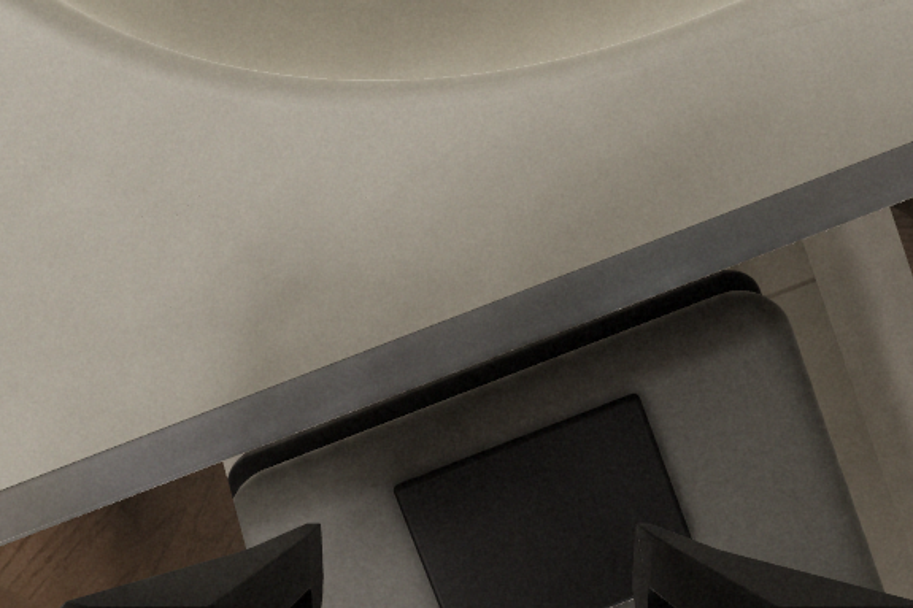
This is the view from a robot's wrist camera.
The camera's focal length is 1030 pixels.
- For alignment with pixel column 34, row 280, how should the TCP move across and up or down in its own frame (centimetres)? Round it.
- left by 8 cm, up by 5 cm
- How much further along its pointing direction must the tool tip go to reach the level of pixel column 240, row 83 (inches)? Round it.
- 1 in
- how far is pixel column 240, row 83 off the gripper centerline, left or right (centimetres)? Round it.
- left by 4 cm
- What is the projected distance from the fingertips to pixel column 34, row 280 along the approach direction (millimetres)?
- 13 mm
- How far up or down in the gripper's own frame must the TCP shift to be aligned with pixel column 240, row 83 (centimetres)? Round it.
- up by 9 cm
